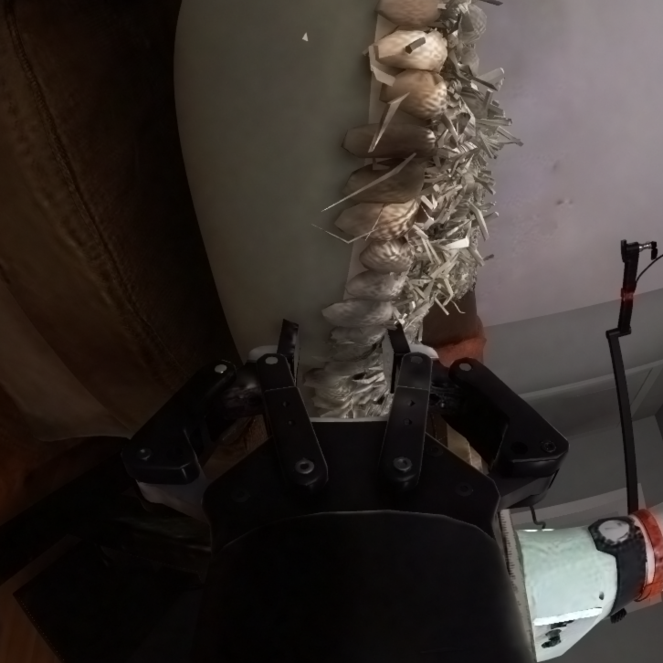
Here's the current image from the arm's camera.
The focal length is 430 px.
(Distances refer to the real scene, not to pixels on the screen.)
The distance of the spot at (x=580, y=243) from the spot at (x=592, y=598) is about 1496 mm.
The straight-line distance between the spot at (x=36, y=67) and the spot at (x=613, y=260) is 1963 mm.
The estimated depth of the spot at (x=36, y=67) from the camera is 202 mm.
